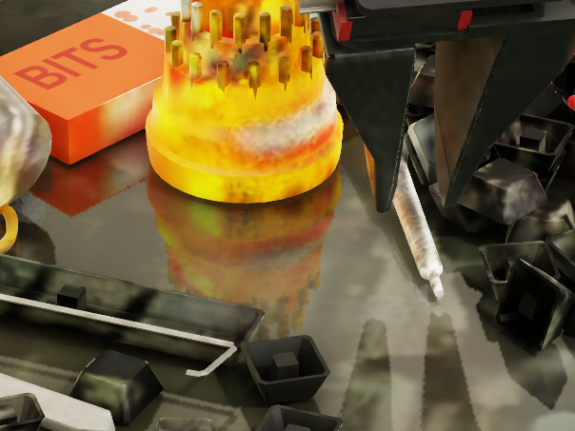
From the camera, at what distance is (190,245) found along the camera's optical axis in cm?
85.0

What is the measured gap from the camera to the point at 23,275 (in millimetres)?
827

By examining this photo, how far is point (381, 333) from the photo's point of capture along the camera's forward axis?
0.817m

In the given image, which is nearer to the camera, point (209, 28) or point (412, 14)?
point (412, 14)

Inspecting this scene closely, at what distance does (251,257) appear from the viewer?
0.845 meters

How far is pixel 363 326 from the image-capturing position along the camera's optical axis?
2.687 feet

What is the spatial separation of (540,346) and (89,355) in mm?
110

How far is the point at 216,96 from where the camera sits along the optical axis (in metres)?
0.854

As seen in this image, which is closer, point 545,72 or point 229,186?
point 545,72

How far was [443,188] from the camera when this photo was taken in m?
0.833

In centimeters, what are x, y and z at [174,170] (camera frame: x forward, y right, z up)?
(86.8, -3.0, 1.2)

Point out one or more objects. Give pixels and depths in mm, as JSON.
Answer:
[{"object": "loose black keycap", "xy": [94, 384], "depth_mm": 783}, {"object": "long black keycap", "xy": [204, 323], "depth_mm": 813}]

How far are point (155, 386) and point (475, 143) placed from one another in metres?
0.099

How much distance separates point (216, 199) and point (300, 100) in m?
0.034

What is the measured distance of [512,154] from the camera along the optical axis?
2.829 ft

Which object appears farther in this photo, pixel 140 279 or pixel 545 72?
pixel 140 279

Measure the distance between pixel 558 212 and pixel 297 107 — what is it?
74 millimetres

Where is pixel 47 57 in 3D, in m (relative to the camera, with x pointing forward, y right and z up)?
(0.905, -0.066, 0.043)
